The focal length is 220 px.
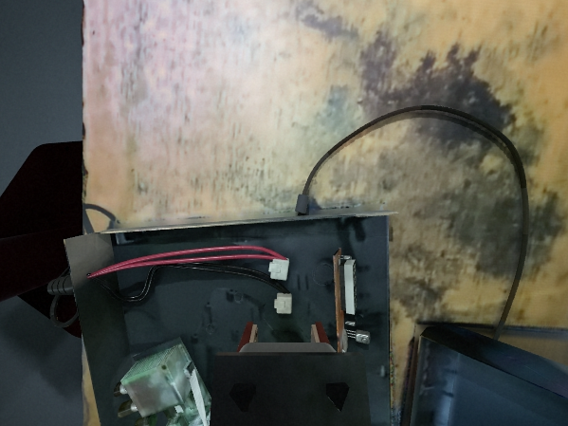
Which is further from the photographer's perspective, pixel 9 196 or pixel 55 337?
pixel 55 337

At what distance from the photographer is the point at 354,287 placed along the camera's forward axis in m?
0.16

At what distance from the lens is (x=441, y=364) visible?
0.19 meters

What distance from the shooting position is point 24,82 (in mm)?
851

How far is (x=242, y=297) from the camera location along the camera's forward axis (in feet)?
0.57

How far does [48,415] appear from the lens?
1.00 m

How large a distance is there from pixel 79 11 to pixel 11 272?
0.97 m

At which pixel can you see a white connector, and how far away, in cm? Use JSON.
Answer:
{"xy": [279, 273], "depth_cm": 16.4}

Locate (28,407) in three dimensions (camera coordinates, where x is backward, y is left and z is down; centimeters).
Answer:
(-99.3, 118.3, 90.3)

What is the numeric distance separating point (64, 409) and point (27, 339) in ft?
1.23

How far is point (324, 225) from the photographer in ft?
0.56

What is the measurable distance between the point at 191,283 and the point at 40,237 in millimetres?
616

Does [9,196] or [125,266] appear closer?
[125,266]

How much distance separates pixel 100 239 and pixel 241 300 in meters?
0.11

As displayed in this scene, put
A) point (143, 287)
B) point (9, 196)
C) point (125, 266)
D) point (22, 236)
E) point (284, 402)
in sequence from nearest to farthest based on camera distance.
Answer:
point (284, 402) → point (125, 266) → point (143, 287) → point (22, 236) → point (9, 196)

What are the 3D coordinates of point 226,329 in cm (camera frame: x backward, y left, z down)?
(-17.7, 4.7, 9.5)

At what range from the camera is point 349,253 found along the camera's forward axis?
17.2 cm

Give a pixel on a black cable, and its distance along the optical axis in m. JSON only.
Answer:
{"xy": [300, 200], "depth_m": 0.165}

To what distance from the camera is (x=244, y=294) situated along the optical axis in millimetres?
174
